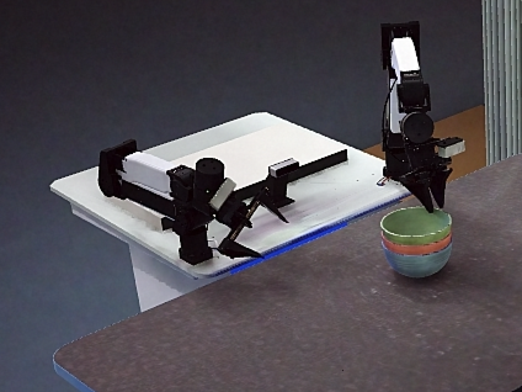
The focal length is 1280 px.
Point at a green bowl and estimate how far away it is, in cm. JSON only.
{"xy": [417, 233], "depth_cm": 272.2}
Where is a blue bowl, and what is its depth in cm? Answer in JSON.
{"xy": [419, 269], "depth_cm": 262.7}
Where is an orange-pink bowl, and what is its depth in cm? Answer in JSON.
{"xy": [436, 245], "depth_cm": 260.9}
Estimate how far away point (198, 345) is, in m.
2.49
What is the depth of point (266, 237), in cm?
290.7
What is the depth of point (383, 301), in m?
2.60
